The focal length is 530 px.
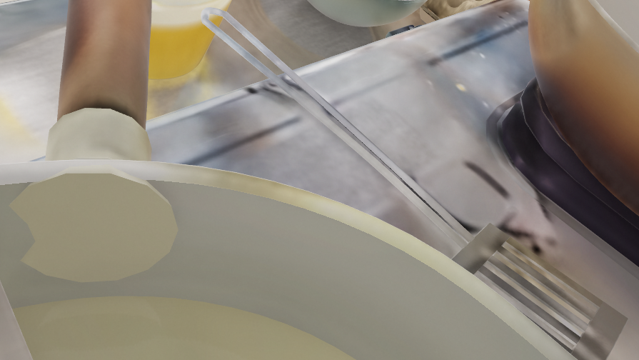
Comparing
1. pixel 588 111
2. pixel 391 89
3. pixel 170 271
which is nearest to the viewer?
pixel 170 271

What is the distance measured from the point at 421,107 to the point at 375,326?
243mm

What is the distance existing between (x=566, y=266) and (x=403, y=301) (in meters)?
0.214

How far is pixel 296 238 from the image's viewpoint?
120 mm

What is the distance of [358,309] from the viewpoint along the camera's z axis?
12.9cm

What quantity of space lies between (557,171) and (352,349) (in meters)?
0.239

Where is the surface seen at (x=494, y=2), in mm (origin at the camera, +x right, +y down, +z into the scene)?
(166, -169, 506)

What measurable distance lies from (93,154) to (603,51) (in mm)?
223

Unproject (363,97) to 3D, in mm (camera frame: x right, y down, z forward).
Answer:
(29, -53, 341)

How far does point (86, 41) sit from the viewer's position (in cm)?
14.7

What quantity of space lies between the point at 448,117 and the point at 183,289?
0.260 metres

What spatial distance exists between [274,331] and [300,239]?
0.033 meters

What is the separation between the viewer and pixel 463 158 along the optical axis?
13.02 inches

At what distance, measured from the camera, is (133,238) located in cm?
11.6

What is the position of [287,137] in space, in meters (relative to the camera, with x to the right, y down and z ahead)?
(-0.018, -0.024, 0.296)

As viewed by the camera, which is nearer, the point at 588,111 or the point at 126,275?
the point at 126,275

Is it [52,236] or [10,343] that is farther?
[52,236]

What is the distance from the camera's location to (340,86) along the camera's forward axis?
341 millimetres

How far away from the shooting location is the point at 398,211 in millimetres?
285

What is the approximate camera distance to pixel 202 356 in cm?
12.8

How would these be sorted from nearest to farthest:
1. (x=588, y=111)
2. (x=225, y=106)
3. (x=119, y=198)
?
(x=119, y=198) < (x=588, y=111) < (x=225, y=106)

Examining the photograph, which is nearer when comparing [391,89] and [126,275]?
[126,275]

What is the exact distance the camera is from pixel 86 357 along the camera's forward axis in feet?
0.395
